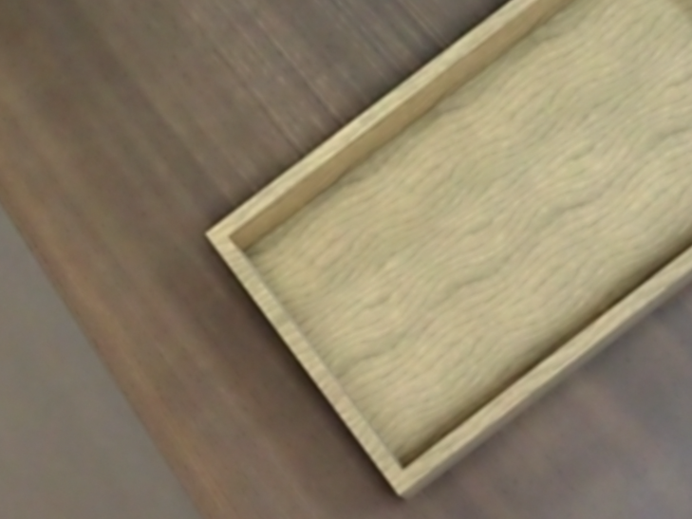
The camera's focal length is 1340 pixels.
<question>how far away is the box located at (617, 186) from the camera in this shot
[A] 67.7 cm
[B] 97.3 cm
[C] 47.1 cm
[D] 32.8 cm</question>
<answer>A</answer>
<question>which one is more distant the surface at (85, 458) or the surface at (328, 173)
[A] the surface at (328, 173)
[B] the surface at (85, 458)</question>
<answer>A</answer>
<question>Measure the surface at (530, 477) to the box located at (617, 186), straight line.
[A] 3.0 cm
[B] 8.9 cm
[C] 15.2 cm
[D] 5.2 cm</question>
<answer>C</answer>
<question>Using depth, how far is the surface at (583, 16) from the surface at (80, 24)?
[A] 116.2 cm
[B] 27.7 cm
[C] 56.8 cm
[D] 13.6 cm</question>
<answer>B</answer>
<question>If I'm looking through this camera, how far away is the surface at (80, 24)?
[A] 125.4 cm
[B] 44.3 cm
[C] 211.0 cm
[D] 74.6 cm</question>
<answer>D</answer>
